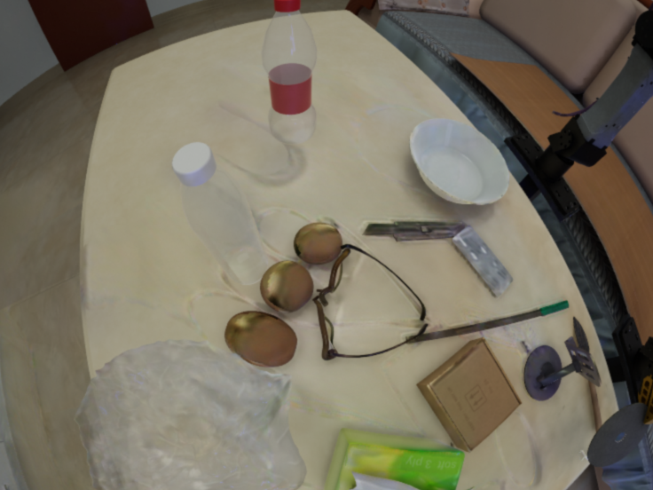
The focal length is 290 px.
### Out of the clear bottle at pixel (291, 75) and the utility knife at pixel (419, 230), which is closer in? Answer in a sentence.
The clear bottle is closer.

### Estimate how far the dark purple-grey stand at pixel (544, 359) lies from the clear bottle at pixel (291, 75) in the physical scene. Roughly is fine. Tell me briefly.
Looks like 0.53 m.

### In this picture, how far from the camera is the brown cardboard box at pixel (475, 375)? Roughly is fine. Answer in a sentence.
The depth is 0.28 m.

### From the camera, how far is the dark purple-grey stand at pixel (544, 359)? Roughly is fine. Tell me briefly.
0.32 m.

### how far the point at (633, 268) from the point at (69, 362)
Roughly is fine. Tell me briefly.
Just about 1.73 m.

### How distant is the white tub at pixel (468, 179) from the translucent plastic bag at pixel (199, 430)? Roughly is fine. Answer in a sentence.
My estimate is 0.51 m.

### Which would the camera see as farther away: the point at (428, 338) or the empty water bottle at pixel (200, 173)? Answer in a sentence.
The point at (428, 338) is farther.

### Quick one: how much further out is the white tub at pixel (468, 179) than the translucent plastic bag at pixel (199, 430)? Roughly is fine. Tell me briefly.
Close to 0.22 m.

